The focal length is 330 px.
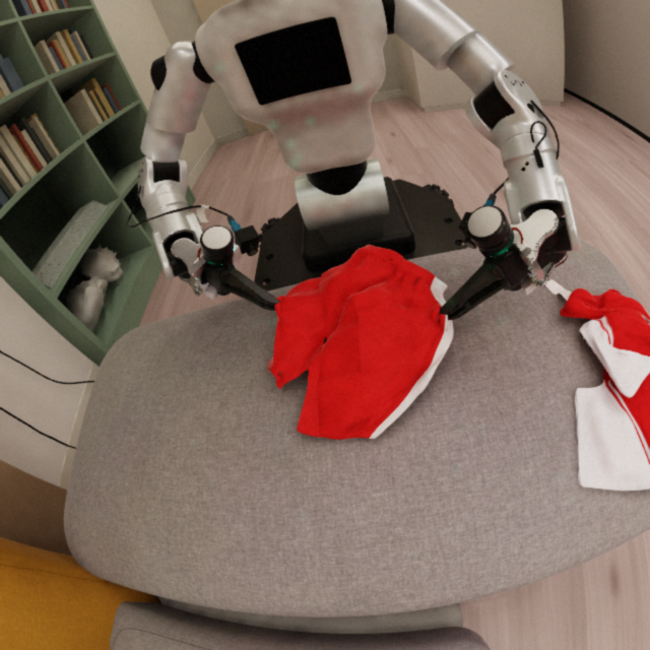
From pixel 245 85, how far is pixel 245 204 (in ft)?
4.427

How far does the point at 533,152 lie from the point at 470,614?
2.597 feet

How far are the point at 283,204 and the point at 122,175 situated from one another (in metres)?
0.964

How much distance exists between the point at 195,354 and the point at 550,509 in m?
0.561

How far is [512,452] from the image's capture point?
317 millimetres

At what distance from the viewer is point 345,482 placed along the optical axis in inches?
13.60

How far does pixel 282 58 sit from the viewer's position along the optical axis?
1.051 ft

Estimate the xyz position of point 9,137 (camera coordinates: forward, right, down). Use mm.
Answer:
(658, -1117, -664)

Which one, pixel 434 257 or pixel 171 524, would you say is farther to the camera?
pixel 434 257

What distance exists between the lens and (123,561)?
1.156ft

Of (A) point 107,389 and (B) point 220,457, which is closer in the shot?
(B) point 220,457

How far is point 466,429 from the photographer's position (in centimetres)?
34.6

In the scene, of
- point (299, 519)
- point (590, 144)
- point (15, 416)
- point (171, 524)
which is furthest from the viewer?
point (590, 144)

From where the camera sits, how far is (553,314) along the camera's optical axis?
1.331ft

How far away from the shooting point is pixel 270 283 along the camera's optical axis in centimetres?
92.0

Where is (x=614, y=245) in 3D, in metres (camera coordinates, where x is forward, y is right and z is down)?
(0.870, 1.065, -0.293)

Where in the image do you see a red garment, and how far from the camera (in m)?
(362, 365), 0.372 m

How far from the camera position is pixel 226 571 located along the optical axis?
323 mm
